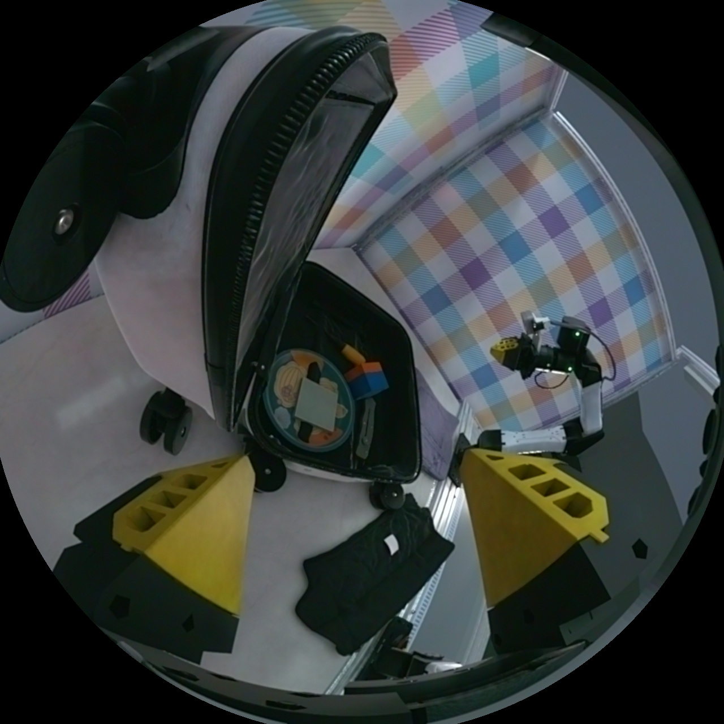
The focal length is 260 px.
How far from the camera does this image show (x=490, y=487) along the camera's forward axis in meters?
0.070

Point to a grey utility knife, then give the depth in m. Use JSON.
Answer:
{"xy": [370, 404], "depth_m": 0.521}

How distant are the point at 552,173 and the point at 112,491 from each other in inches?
48.36

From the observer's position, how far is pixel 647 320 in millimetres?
505

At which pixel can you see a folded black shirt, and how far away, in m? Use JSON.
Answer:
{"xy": [402, 542], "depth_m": 0.417}

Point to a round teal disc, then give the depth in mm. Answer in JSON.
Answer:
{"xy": [280, 406], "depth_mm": 383}

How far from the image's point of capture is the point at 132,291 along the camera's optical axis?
0.251 feet

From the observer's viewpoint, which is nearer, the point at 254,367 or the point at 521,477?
the point at 521,477

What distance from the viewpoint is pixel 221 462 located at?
7.8cm

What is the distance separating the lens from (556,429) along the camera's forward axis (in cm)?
57.0

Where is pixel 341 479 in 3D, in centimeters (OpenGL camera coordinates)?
(-3.3, -18.7, -38.1)

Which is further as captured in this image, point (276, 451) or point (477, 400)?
point (477, 400)

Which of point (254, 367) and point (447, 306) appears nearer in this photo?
point (254, 367)

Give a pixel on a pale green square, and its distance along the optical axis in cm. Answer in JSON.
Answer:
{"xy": [319, 401], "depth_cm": 43.0}

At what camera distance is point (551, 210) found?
1.870 ft

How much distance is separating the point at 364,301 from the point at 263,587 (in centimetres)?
55.7

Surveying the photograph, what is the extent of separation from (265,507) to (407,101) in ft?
2.332

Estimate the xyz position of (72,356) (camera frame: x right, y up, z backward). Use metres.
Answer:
(-0.382, 0.008, -0.184)

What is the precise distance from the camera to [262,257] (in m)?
0.157

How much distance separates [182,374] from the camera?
13.4cm

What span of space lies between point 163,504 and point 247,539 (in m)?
0.306
